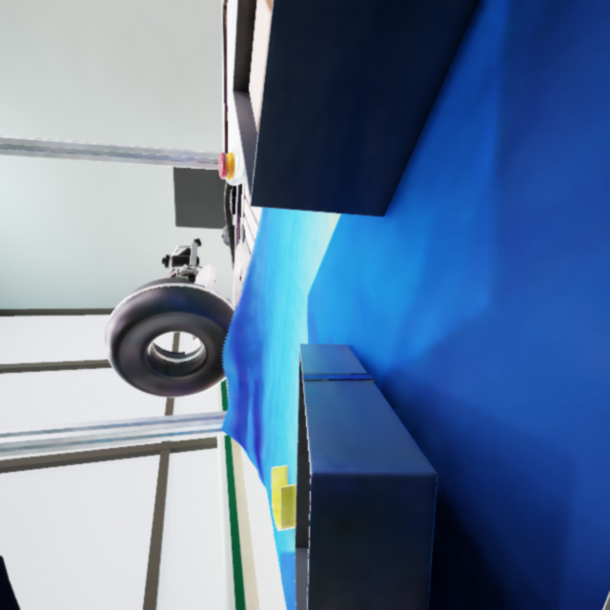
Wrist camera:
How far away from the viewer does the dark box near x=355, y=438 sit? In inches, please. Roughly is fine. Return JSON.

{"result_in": 4}

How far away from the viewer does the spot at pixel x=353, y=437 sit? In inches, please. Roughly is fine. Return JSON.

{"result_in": 4}

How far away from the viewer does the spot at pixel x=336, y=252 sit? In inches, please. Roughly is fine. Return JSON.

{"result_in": 10}

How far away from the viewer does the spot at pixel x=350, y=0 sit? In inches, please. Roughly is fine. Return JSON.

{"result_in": 5}

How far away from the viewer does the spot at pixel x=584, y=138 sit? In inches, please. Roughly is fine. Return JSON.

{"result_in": 4}

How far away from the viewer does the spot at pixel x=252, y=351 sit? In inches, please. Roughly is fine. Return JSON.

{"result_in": 23}

